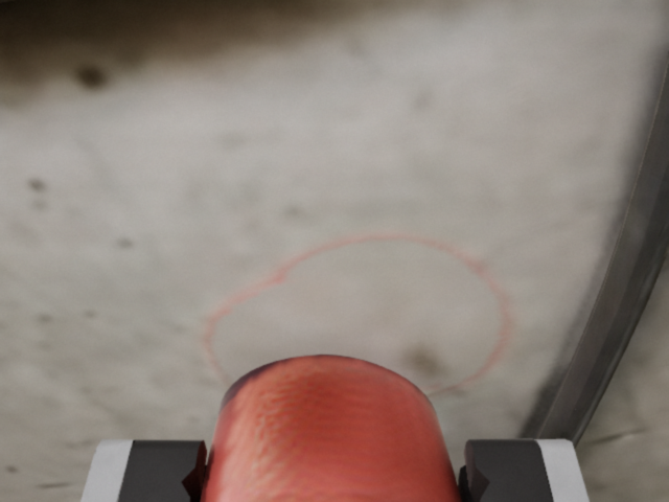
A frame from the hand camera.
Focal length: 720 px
1. For this photo, is the point at (581, 345) or the point at (118, 453) closer to the camera?
The point at (118, 453).
2. For this photo, is the point at (613, 332) or the point at (225, 498) closer to the camera?
The point at (225, 498).
3. depth of the point at (616, 289)
117 millimetres.
